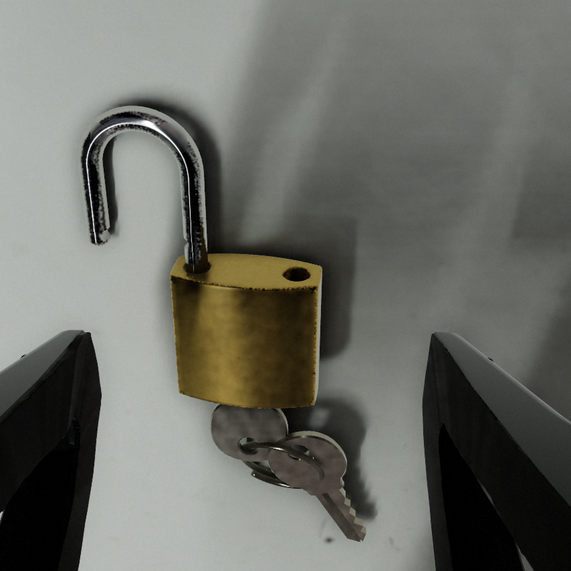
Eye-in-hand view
**Question:** Please report the distance between the lens and the gold padlock at (223, 352). (Unit: inches) Round it. Digits only.
**Answer:** 6

**Question:** What's the camera depth reading for the keys at (319, 478) in inches? Round it. Digits only.
**Answer:** 6

**Question:** what depth is the point at (24, 491) at
(Unit: inches) Round it. Digits only.
**Answer:** 4

**Question:** How far back from the lens is the point at (515, 368) in inches? Round it. Digits only.
**Answer:** 6

**Question:** Estimate how far from the lens the point at (422, 87) is. (Unit: inches) Round it. Digits only.
**Answer:** 5

**Question:** Give me the difference in range between the point at (277, 556) and the point at (280, 439), the first being farther. (Unit: inches) Round it. Digits only.
**Answer:** 1

**Question:** Estimate the camera's range to the point at (81, 316). (Unit: inches) Round it. Digits only.
**Answer:** 6

